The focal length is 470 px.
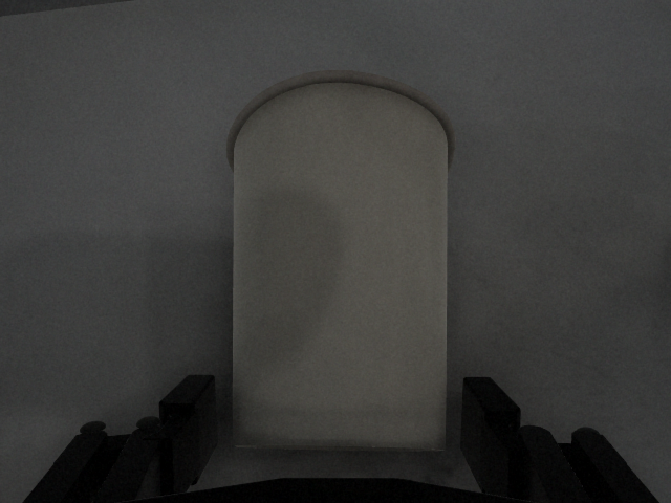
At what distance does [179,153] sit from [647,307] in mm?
188

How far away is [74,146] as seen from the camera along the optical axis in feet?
0.594

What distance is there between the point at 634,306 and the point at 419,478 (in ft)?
0.346

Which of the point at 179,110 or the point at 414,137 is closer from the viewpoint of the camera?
the point at 414,137

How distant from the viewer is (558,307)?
170mm

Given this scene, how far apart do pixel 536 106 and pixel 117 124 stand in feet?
0.622

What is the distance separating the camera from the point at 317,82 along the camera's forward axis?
11.3 centimetres

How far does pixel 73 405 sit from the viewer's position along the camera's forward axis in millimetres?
134

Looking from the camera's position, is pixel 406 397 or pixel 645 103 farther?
pixel 645 103

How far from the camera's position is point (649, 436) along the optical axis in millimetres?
150

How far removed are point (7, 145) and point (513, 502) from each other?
201mm

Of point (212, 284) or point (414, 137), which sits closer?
point (414, 137)

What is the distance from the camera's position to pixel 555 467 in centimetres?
7.7

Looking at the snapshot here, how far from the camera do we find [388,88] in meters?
0.114

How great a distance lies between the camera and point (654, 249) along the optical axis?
19.0cm

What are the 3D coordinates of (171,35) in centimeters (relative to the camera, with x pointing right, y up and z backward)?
(-7.7, 10.2, -22.1)

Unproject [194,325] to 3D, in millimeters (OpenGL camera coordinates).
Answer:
(-45, -24, -150)
